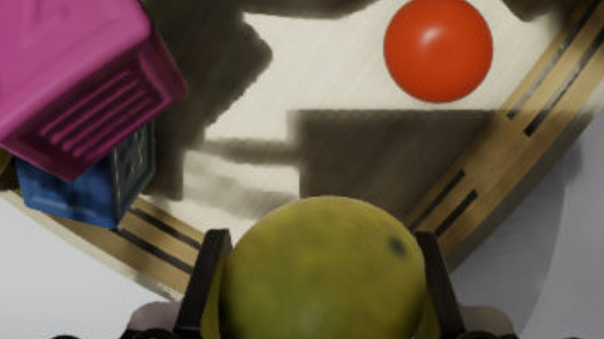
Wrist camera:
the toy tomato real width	4 centimetres
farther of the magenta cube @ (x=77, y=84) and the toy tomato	the toy tomato
